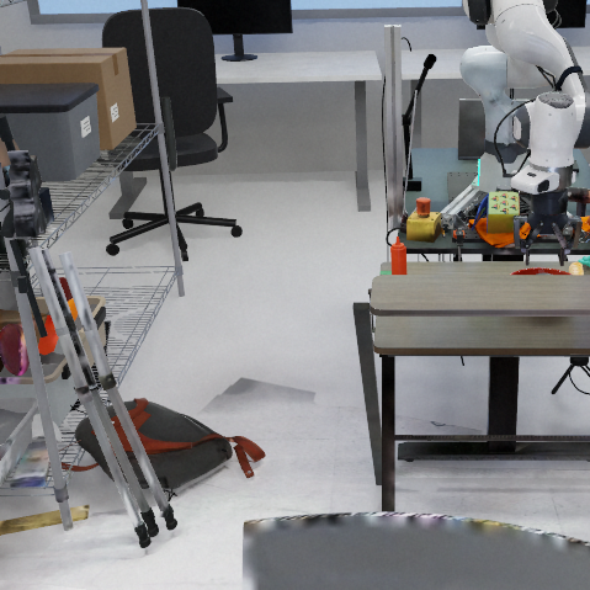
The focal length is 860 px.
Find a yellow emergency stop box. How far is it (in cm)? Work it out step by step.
Pixel: (429, 222)
Edge pixels: (420, 198), (420, 241)
Span in pixels = 241 - 198 = 43 px
Physical span ≈ 10.9 cm
Depth = focal length × physical span / span in pixels = 860 × 10.9 / 43 = 218.0 cm
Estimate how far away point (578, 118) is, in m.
1.75
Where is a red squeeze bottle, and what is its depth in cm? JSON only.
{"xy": [397, 266], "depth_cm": 193.7}
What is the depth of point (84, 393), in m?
2.05
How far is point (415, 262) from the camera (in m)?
2.08
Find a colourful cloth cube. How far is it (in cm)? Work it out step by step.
Pixel: (503, 210)
Edge pixels: (495, 192), (495, 234)
Span in pixels = 234 - 192 = 42 px
Physical span ≈ 10.5 cm
Depth = focal length × physical span / span in pixels = 860 × 10.5 / 42 = 215.0 cm
